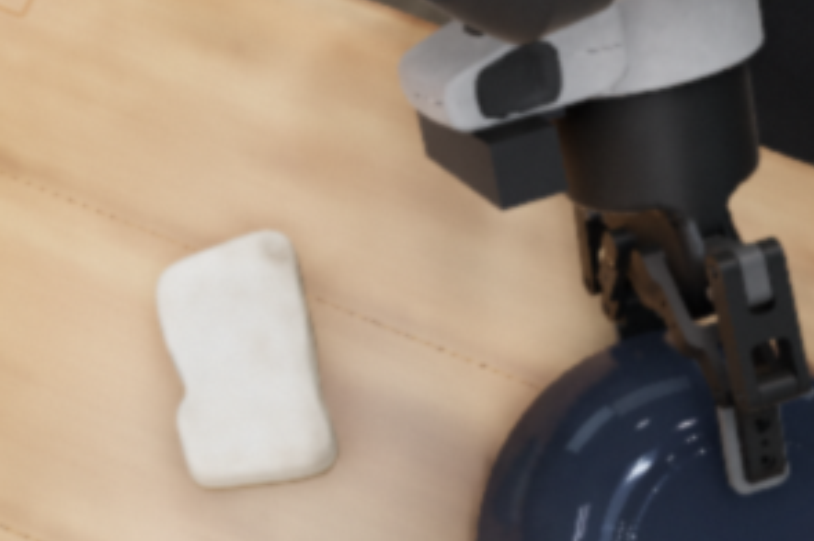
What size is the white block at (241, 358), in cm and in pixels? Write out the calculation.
Actual span: about 10.9 cm
Opposite edges: (218, 246), (268, 485)
Span in pixels = sqrt((268 - 218)^2 + (485 - 246)^2) = 244 px
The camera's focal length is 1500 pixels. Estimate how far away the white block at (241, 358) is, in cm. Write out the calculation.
Depth = focal length * actual span / span in pixels = 1500 * 10.9 / 244 = 67.0 cm
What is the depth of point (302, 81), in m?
0.72
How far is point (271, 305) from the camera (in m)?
0.67
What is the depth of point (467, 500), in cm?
66.7
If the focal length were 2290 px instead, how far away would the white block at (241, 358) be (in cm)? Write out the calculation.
Depth = focal length * actual span / span in pixels = 2290 * 10.9 / 244 = 102.3 cm
